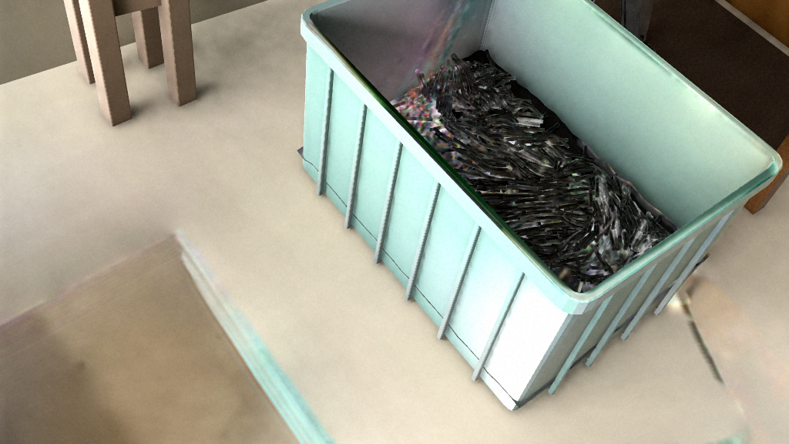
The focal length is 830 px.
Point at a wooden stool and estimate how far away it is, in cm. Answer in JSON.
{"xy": [95, 23], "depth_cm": 131.9}
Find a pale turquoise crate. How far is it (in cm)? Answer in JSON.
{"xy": [349, 105], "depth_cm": 124.1}
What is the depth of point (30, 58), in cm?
158.0
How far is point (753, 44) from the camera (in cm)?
189.3
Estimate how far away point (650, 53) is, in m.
1.285
